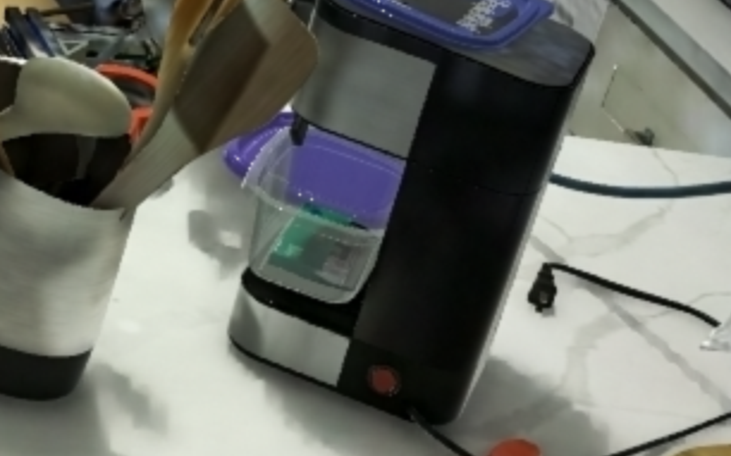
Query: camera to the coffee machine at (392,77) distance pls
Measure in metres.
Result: The distance between the lens and the coffee machine at (392,77) is 1.08 metres.
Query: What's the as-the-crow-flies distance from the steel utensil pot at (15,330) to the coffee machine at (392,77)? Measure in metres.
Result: The real-world distance between the steel utensil pot at (15,330) and the coffee machine at (392,77) is approximately 0.27 metres.
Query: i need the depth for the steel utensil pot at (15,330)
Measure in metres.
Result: The steel utensil pot at (15,330) sits 1.04 metres from the camera.
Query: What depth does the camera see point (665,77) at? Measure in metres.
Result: Along the camera's viewing axis, point (665,77) is 2.19 metres out.
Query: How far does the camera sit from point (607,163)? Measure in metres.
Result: Point (607,163) is at a depth of 1.68 metres.
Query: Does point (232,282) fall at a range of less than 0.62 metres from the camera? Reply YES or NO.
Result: NO
